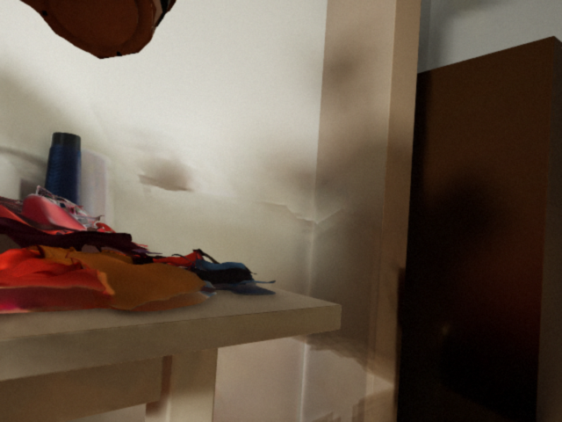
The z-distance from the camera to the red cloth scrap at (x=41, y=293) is 0.233m.
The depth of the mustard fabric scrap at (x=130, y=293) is 0.254m.
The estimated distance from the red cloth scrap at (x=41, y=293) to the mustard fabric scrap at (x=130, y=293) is 0.047m.
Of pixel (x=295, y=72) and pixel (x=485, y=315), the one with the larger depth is pixel (x=485, y=315).
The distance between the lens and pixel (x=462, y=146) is 1.445m.
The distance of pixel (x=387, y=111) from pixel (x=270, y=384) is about 0.767m.
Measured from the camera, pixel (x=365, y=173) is 1.065m away.
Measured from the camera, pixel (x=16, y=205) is 0.517m away.
